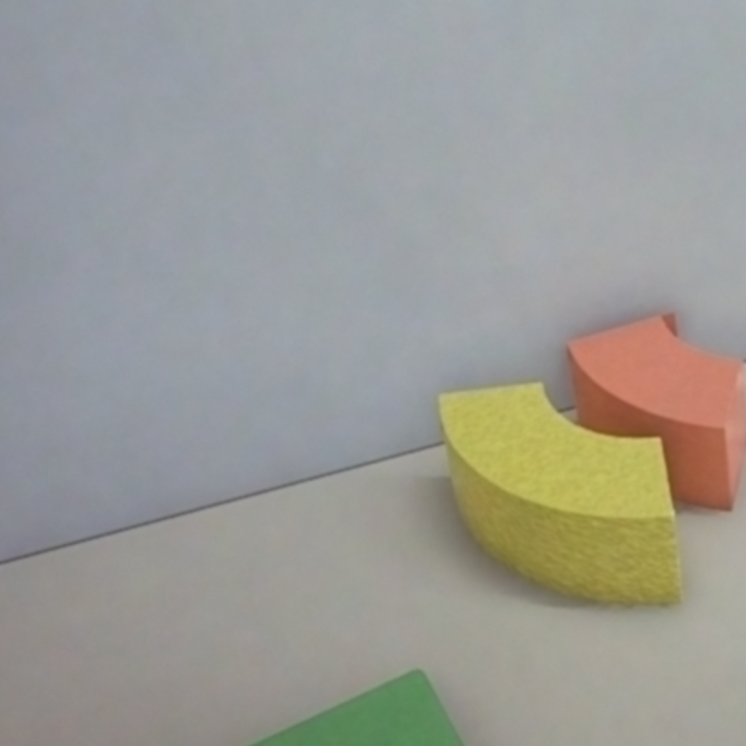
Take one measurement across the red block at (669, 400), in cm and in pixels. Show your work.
True size ≈ 9.3 cm
Edge pixels: (589, 337), (744, 459)
Size in the image = √((744 − 589)² + (459 − 337)²) = 197 px
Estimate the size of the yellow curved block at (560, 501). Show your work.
True size ≈ 8.4 cm
Edge pixels: (549, 403), (571, 595)
Size in the image = √((571 − 549)² + (595 − 403)²) = 193 px
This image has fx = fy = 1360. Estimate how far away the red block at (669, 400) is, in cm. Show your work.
Depth = focal length × true size / size in the image = 1360 × 9.3 / 197 = 64.2 cm
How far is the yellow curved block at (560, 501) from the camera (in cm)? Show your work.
Depth = focal length × true size / size in the image = 1360 × 8.4 / 193 = 59.2 cm
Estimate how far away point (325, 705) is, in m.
0.542
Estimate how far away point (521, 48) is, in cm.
59.8
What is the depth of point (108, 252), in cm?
58.6
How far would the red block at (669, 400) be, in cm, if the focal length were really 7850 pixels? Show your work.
Depth = focal length × true size / size in the image = 7850 × 9.3 / 197 = 370.6 cm
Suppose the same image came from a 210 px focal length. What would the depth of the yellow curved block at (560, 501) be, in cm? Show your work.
Depth = focal length × true size / size in the image = 210 × 8.4 / 193 = 9.1 cm
